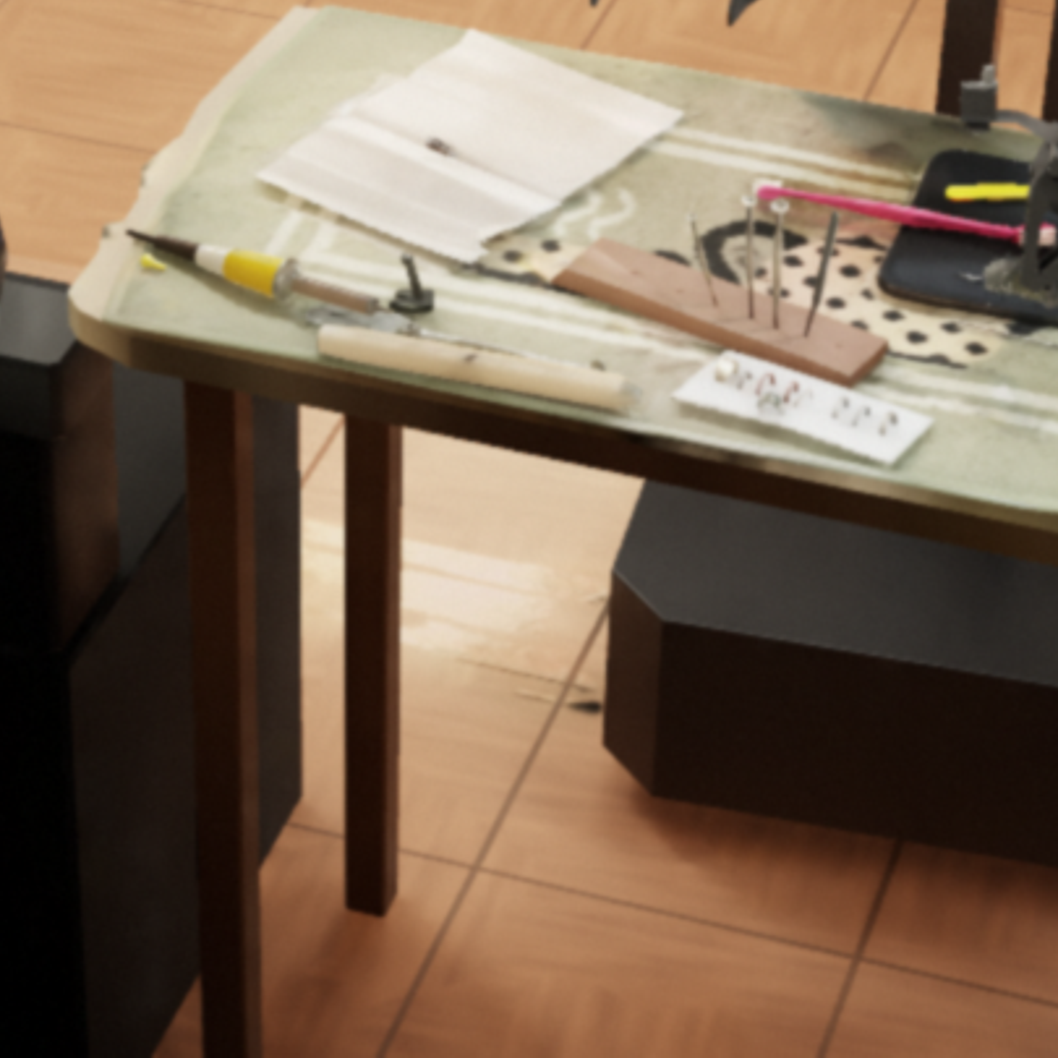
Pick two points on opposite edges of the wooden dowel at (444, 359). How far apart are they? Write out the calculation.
Actual size ≈ 23.3 cm
Opposite edges: (319, 337), (642, 396)
Size in the image = √((642 − 319)² + (396 − 337)²) = 328 px
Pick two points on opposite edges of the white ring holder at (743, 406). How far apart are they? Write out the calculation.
Actual size ≈ 16.4 cm
Opposite edges: (697, 373), (916, 439)
Size in the image = √((916 − 697)² + (439 − 373)²) = 229 px
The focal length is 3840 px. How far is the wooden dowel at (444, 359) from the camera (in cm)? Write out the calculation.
Distance from the camera = focal length × actual size / size in the image = 3840 × 23.3 / 328 = 272.8 cm
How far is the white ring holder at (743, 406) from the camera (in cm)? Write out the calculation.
Distance from the camera = focal length × actual size / size in the image = 3840 × 16.4 / 229 = 275.0 cm
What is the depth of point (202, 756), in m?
2.99
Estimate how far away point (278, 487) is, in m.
3.37
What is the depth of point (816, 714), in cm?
348.5
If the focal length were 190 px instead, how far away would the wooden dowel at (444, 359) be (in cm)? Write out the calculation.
Distance from the camera = focal length × actual size / size in the image = 190 × 23.3 / 328 = 13.5 cm
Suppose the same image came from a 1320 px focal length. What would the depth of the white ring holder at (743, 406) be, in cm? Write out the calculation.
Distance from the camera = focal length × actual size / size in the image = 1320 × 16.4 / 229 = 94.5 cm
